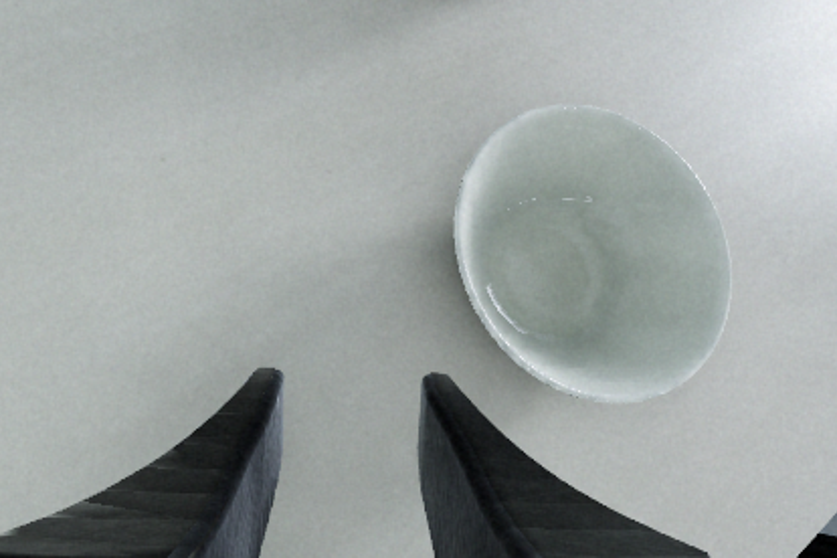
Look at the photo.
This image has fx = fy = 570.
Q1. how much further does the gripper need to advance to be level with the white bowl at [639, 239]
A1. Roughly 16.0 cm

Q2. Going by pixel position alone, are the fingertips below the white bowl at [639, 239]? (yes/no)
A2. Yes

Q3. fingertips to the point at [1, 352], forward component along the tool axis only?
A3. Roughly 9.9 cm

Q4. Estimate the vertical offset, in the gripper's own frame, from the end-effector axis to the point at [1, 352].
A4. Down by 3.4 cm

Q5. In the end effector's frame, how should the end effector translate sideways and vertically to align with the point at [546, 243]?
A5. Right by 9.7 cm, down by 1.5 cm

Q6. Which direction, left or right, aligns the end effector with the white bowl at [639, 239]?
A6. Right

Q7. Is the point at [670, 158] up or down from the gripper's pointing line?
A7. Up

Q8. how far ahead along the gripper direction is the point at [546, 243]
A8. Roughly 16.5 cm

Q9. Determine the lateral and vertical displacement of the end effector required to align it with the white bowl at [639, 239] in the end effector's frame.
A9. Right by 14.3 cm, down by 1.2 cm

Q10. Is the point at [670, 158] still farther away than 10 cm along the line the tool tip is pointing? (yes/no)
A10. Yes

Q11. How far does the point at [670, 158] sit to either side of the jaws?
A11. Right by 14.7 cm

